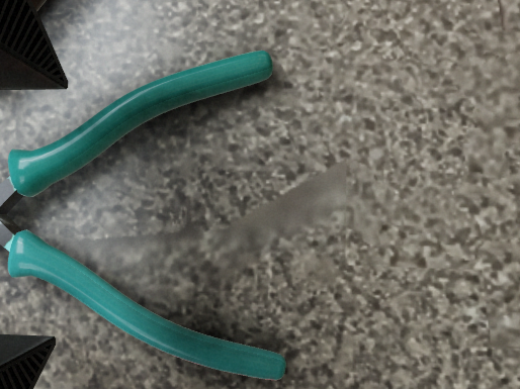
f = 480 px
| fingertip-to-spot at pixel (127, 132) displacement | Right by 0.030 m, up by 0.033 m and forward by 0.007 m. |
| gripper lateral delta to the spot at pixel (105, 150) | Right by 0.021 m. |
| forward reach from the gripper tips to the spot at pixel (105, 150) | 0.007 m. |
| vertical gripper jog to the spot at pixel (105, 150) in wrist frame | Up by 0.026 m. |
